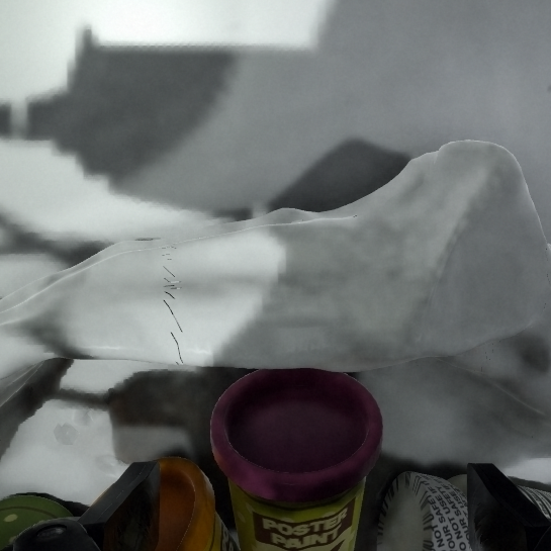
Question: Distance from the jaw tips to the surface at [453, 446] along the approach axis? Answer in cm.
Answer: 3.6 centimetres

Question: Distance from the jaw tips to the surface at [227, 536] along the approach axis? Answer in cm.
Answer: 1.7 centimetres

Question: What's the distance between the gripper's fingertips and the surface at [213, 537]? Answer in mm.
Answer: 35 millimetres

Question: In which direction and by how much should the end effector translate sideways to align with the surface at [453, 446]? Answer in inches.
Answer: 2.0 inches right

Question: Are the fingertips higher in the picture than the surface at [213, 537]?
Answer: yes

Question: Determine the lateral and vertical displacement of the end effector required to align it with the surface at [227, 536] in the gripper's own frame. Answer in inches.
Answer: 1.0 inches left / 0.9 inches down

